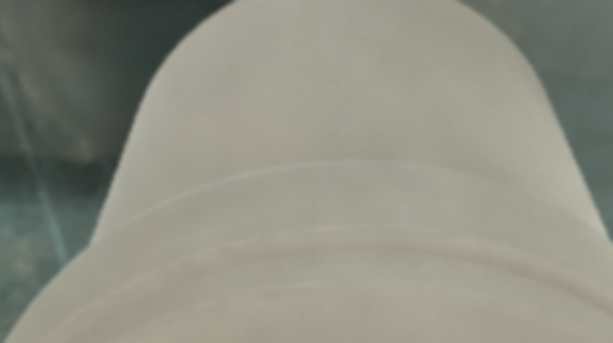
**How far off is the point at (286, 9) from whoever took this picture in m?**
0.126 metres

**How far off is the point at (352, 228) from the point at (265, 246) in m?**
0.006 metres

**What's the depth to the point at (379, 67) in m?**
0.110 metres

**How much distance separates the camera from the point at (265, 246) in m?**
0.077 metres

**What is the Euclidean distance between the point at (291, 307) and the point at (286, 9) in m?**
0.058 metres

